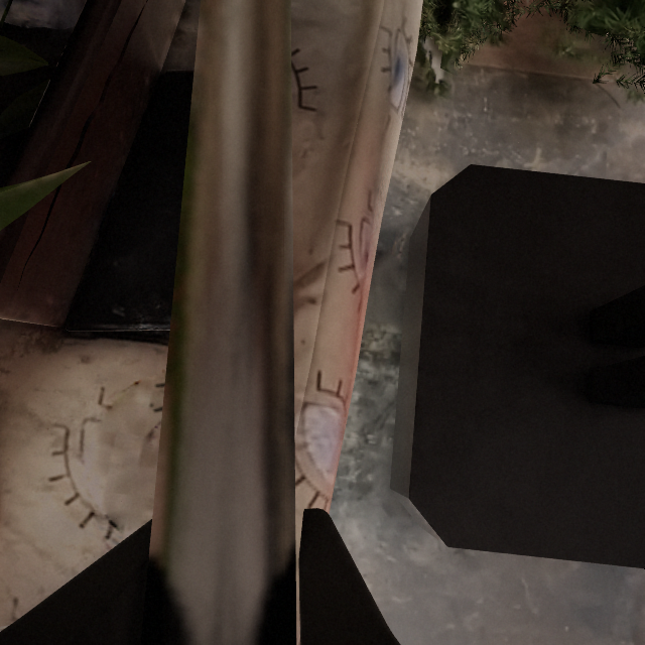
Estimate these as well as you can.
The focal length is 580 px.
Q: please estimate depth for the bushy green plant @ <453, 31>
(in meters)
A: around 1.128 m
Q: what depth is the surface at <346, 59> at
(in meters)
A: around 0.376 m
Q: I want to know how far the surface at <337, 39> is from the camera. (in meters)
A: around 0.379 m
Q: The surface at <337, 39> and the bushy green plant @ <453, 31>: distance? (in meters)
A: around 0.873 m
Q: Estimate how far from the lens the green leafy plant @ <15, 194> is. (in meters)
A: around 0.090 m
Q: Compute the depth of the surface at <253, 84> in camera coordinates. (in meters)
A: around 0.091 m
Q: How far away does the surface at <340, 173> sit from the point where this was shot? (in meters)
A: around 0.359 m
